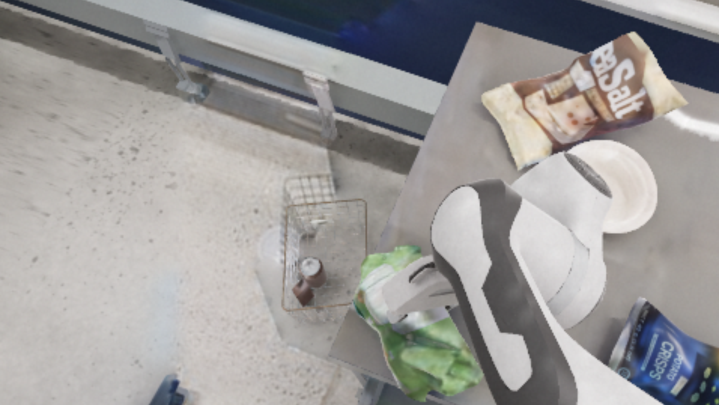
The surface at (402,384) has a depth from the camera of 71.8 cm.
Along the camera's viewing axis, the surface at (506,125) is 88.2 cm out.
The estimated depth of the surface at (594,276) from the camera is 50.2 cm.
Of the surface at (507,309) and the surface at (661,393), the camera is farther from the surface at (661,393).
From the lens, the surface at (531,310) is about 38.6 cm away.
As far as I can tell, the surface at (501,350) is 39.1 cm from the camera.
